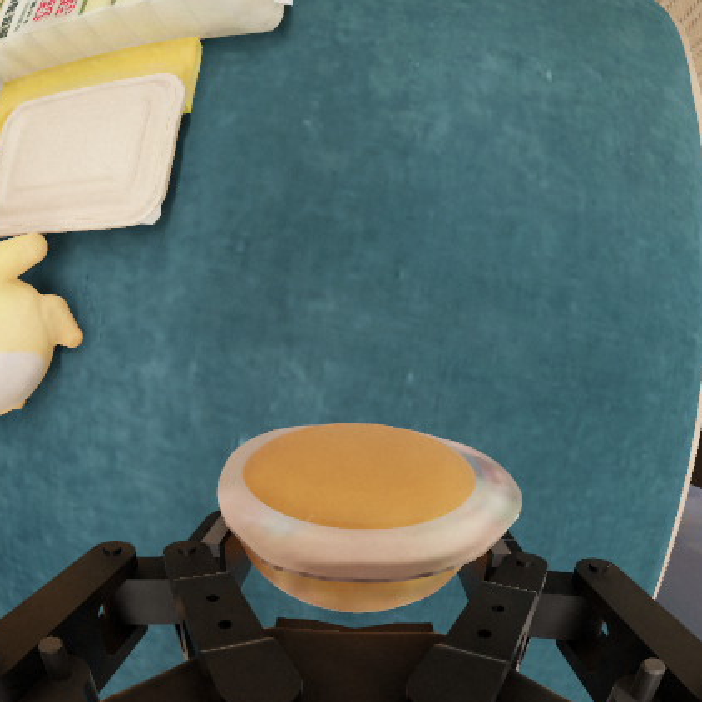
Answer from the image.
Prompt: Quick check: fingertips to the food box seen at (85, 162), along the approach axis, how far?
Response: 14.9 cm

Prompt: What direction, left or right, puts the gripper in line with the yellow plush toy seen at (7, 336)?
Response: left

Prompt: Which way should the end effector shift to line up with the food box seen at (85, 162), left or right?
Response: left

Prompt: Compute the distance along the gripper's forward axis from the finger tips to the yellow plush toy seen at (7, 336).
Response: 10.0 cm

